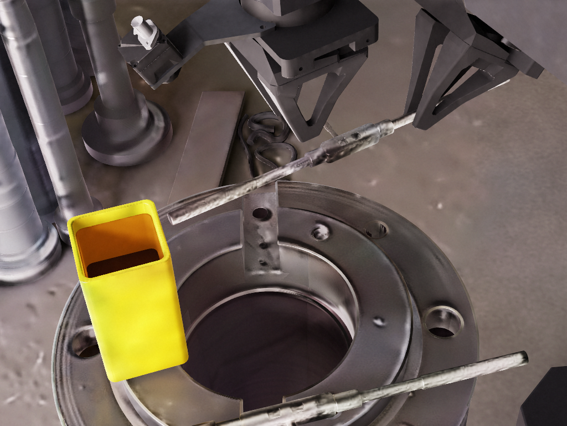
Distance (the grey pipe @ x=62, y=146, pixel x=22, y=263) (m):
0.26
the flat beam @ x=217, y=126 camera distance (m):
2.19
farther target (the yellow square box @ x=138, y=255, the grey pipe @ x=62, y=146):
grey pipe
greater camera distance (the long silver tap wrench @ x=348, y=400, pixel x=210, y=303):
pixel x=210, y=303
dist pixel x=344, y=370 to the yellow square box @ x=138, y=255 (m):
0.14
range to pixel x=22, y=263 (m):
1.90
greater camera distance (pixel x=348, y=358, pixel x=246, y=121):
pixel x=246, y=121
